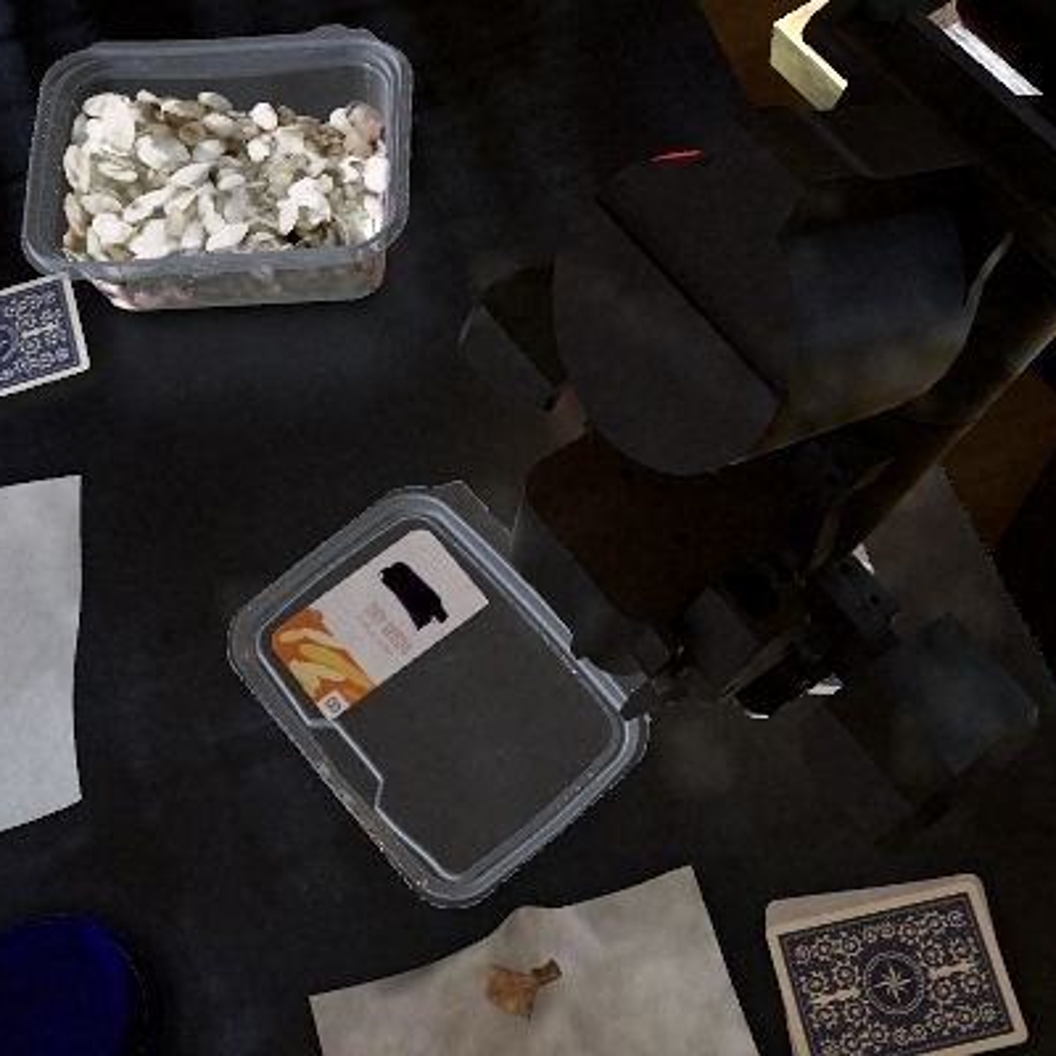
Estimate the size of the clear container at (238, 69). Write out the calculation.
Actual size ≈ 18.4 cm
Edges: (29, 178), (409, 158)
Size in the image = √((409 - 29)² + (178 - 158)²) = 381 px
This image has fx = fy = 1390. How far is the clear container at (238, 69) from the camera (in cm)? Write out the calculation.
Distance = focal length × actual size / size in the image = 1390 × 18.4 / 381 = 67.1 cm
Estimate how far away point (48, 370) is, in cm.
69.5
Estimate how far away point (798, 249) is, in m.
0.233
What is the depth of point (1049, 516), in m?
0.846
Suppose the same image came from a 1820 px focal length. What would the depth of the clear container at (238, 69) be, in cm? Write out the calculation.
Distance = focal length × actual size / size in the image = 1820 × 18.4 / 381 = 87.9 cm
